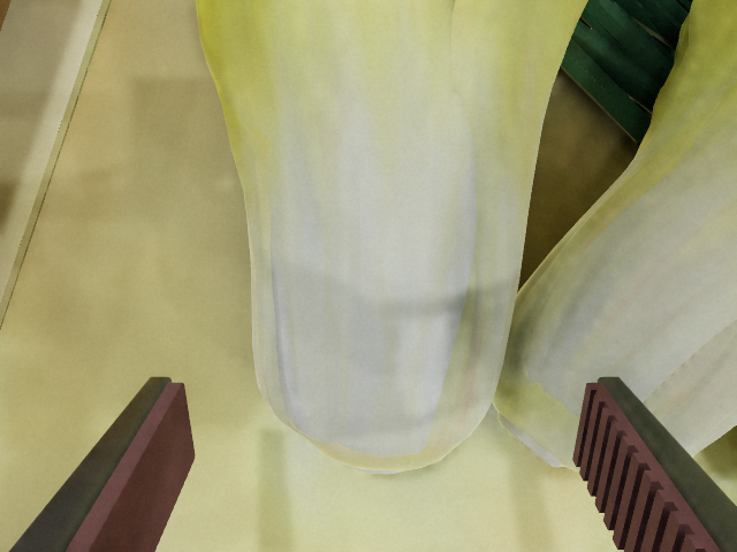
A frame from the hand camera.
Shift needed to aim at the surface at (x=590, y=520), excluding any forward motion? [cm]
right 8.5, down 10.2
How far do the arm's fingertips sit from the surface at (x=475, y=542)? [cm]
11.7
What is the current distance between the fingertips and the surface at (x=275, y=361)? [cm]
3.1
How far into the scene is the surface at (x=590, y=520), counting from the camera? [cm]
21.5
